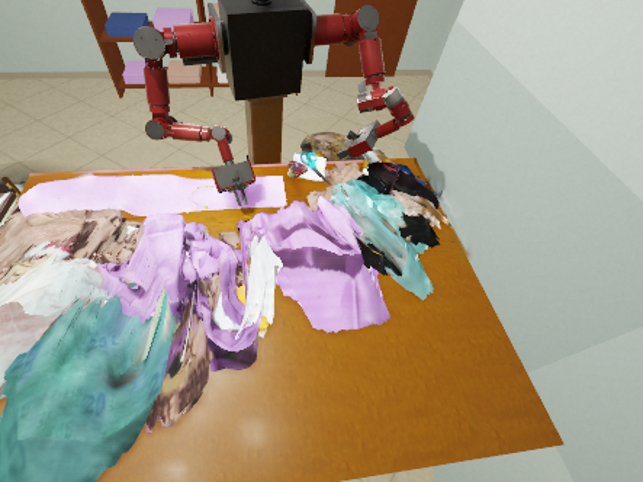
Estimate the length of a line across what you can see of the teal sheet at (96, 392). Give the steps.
Real span: about 36.5 cm
Endpoints: (8, 366), (150, 409)
Span in the image = sqrt((150 - 8)^2 + (409 - 366)^2) = 148 px
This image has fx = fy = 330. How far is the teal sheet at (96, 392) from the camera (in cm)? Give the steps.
Depth = focal length * real span / span in the image = 330 * 36.5 / 148 = 81.4 cm
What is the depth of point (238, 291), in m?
1.060
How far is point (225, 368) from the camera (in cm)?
92.9
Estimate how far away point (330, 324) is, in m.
1.012
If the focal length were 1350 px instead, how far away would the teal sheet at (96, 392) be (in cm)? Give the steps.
Depth = focal length * real span / span in the image = 1350 * 36.5 / 148 = 332.9 cm
